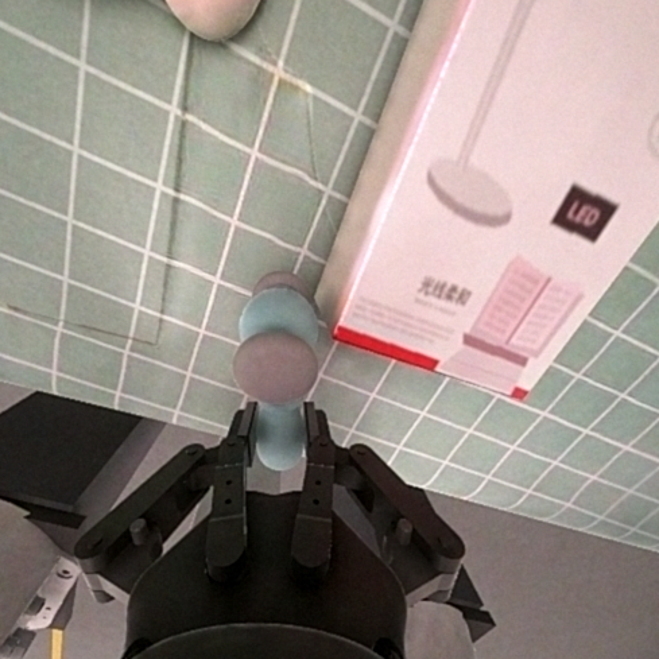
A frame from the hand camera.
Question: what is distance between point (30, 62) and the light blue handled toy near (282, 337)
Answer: 20.2 cm

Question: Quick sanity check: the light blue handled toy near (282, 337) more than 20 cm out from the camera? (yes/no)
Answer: no

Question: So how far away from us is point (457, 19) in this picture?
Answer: 10.3 cm

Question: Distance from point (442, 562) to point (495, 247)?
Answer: 11.3 cm

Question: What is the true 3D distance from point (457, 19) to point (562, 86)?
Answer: 3.9 cm

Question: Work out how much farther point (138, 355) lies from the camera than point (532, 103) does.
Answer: 8.0 cm

